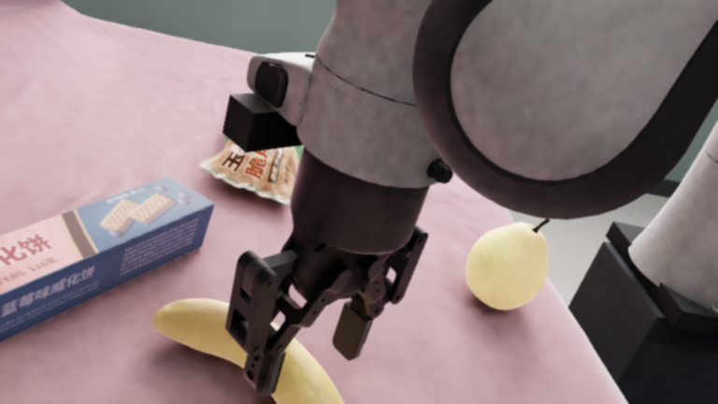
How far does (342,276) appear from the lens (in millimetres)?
417

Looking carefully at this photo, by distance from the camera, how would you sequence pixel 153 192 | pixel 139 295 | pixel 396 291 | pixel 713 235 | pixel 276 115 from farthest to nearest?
pixel 713 235 > pixel 153 192 > pixel 139 295 > pixel 396 291 > pixel 276 115

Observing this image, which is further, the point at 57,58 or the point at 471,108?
the point at 57,58

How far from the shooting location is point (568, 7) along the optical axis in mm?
218

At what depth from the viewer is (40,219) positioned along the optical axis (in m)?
0.581

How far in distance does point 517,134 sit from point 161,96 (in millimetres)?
686

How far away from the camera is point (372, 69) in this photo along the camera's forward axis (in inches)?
13.46

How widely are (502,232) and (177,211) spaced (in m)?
0.283

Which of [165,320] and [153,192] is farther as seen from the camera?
[153,192]

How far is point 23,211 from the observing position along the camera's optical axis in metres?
0.585

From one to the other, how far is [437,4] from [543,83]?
52mm

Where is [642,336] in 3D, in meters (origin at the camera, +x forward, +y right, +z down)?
(0.757, 0.299, 0.141)

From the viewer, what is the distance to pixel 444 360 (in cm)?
57.5

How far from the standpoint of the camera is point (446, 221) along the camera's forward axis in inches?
30.81

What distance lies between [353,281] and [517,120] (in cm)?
23.5

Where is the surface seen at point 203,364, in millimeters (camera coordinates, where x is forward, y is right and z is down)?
(497, -108, 112)

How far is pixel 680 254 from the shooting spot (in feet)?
2.460
